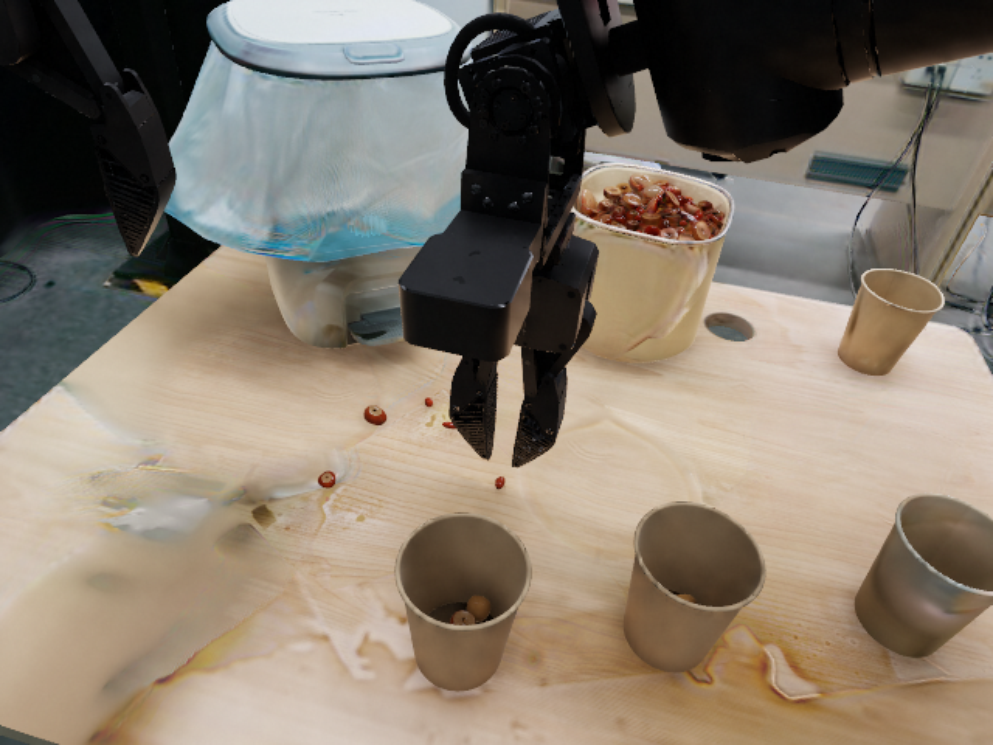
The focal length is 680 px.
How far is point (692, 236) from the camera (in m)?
0.583
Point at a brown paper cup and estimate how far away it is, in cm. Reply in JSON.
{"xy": [917, 585], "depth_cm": 38.9}
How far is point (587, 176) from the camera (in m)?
0.644
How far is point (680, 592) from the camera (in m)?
0.440
